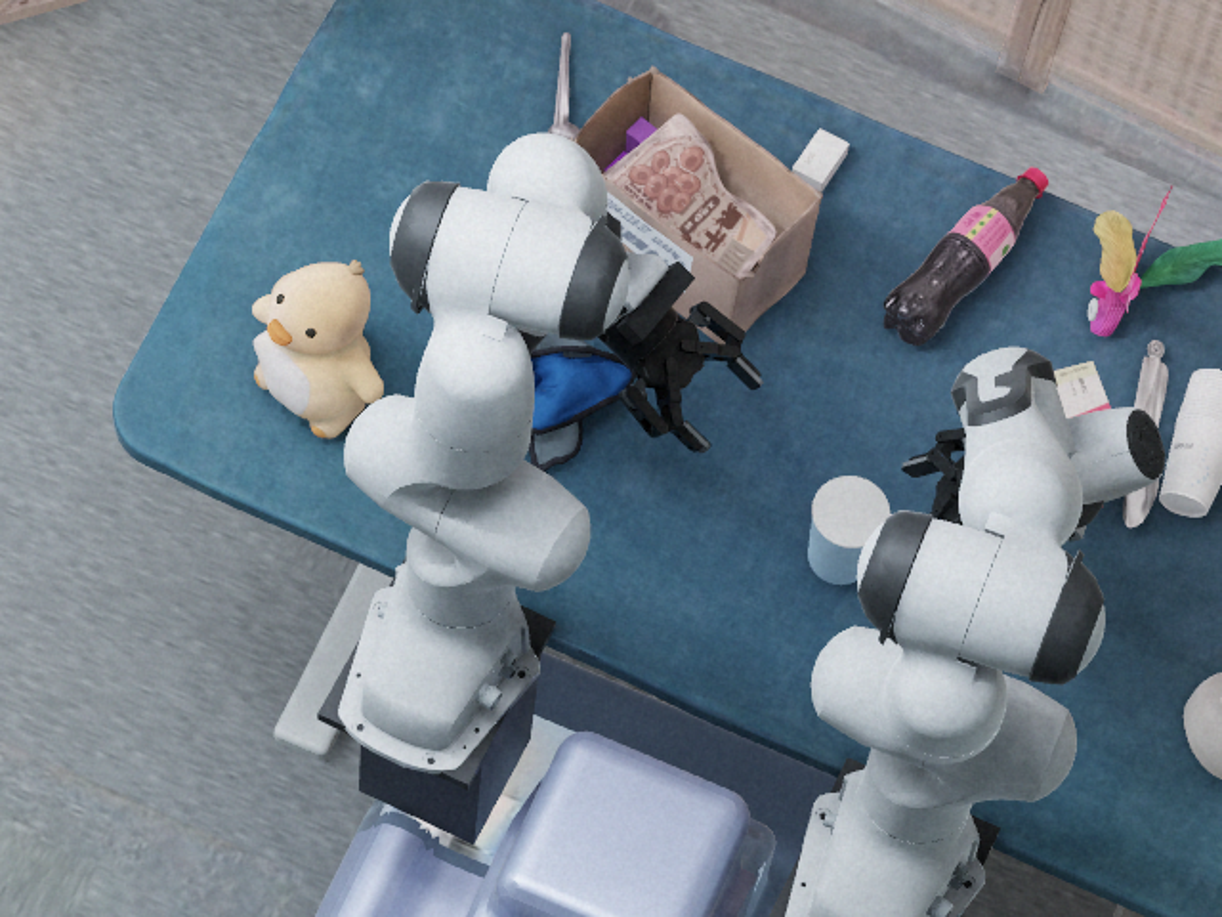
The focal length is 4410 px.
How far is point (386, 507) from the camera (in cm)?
421.1
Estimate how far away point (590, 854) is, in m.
4.396
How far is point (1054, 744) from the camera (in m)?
4.093
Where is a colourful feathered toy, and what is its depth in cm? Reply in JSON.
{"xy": [1203, 256], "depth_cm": 474.9}
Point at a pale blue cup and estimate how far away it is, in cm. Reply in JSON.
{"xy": [821, 554], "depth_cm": 452.5}
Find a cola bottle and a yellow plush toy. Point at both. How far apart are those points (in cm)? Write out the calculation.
Cola bottle: at (961, 253), depth: about 469.1 cm
Yellow plush toy: at (335, 388), depth: about 454.9 cm
Offset across the image: about 67.3 cm
Depth offset = 469.1 - 454.9 = 14.2 cm
Total distance = sqrt(offset across the image^2 + depth offset^2) = sqrt(67.3^2 + 14.2^2) = 68.8 cm
